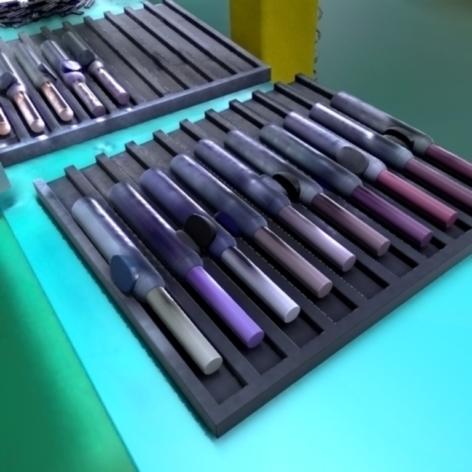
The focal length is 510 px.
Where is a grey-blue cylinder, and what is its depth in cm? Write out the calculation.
Location: (126, 266)
Edge pixels: (134, 295), (159, 274)
Apparent size = √((159 − 134)² + (295 − 274)²) = 33 px
Physical size ≈ 2.6 cm
Distance from the camera = focal length × physical size ÷ apparent size = 510 × 2.6 ÷ 33 = 40.2 cm
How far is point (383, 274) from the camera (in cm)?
42.0
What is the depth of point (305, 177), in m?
0.490
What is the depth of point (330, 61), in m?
2.365
